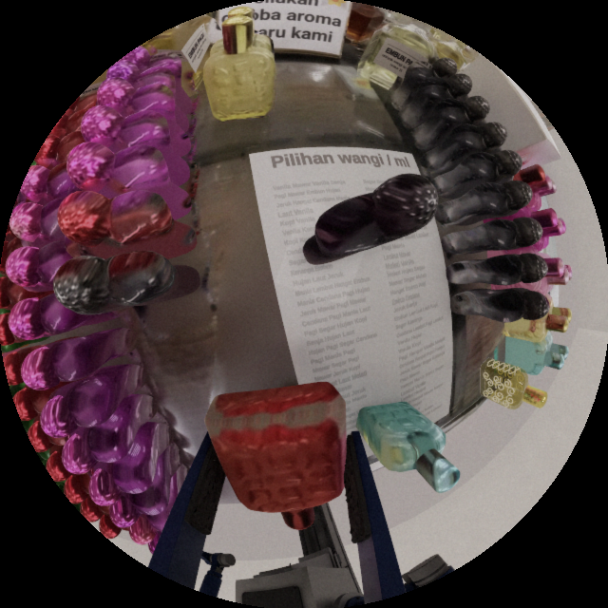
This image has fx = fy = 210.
1. Is the camera closer to the black bottle near 467,303 than to the purple bottle near 93,394?
[1] No
[2] Yes
1
2. Compare the depth of the spot at 395,431 and the spot at 407,253. Which is farther?
[1] the spot at 407,253
[2] the spot at 395,431
1
3. Could you estimate how far the red perfume bottle near 278,427 is from the camera?
[1] 71 mm
[2] 36 mm
[3] 18 mm
[4] 9 mm
1
4. Is the spot at 504,247 more distant from the camera than 60 mm?
[1] Yes
[2] No
1
5. The spot at 298,425 is it farther from camera than the spot at 398,389?
[1] Yes
[2] No
2
6. Please determine whether the spot at 509,314 is closer to the camera than the spot at 464,190.
[1] Yes
[2] No
1
7. Please estimate how far the purple bottle near 93,394 lies from the red perfume bottle near 278,427.
[1] 258 mm
[2] 127 mm
2
8. Find the real distance, not the image one, between the spot at 504,247 and the black bottle near 467,303.
[1] 70 mm
[2] 135 mm
1
